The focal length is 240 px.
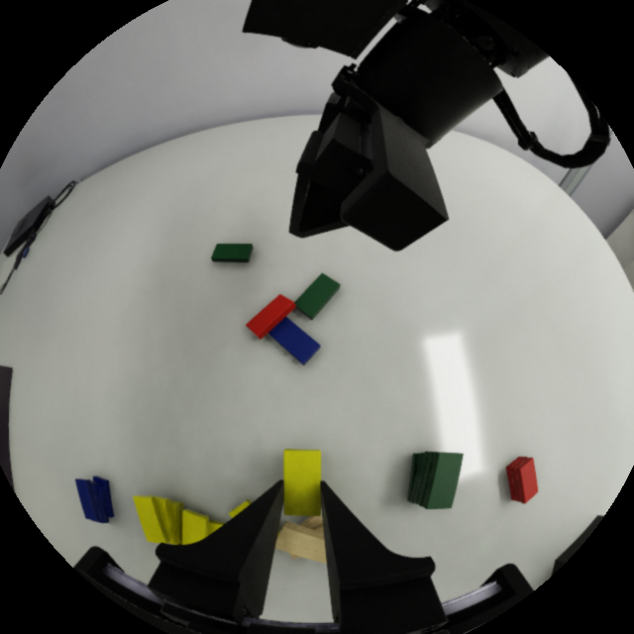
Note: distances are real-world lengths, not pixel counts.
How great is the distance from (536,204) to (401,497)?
59.7 cm

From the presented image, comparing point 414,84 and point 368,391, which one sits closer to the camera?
point 414,84

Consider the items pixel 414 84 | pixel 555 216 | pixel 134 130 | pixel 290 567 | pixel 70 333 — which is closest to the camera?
pixel 414 84

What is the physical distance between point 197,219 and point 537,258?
1.646 feet

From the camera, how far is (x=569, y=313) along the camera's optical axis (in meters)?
0.218

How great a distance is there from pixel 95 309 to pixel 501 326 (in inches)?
18.98

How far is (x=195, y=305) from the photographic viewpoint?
0.709ft

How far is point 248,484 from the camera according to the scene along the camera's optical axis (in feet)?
0.497

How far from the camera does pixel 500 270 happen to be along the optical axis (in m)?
0.241

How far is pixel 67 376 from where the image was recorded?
17.6cm

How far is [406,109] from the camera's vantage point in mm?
62

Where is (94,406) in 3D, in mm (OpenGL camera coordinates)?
(-237, -96, -166)

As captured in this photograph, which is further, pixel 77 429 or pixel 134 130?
pixel 134 130

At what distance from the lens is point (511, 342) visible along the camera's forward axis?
20.2cm

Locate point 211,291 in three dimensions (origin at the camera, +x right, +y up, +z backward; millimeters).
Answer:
(-105, 25, -223)

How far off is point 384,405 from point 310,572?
0.162m

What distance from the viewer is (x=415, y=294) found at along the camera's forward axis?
223 mm
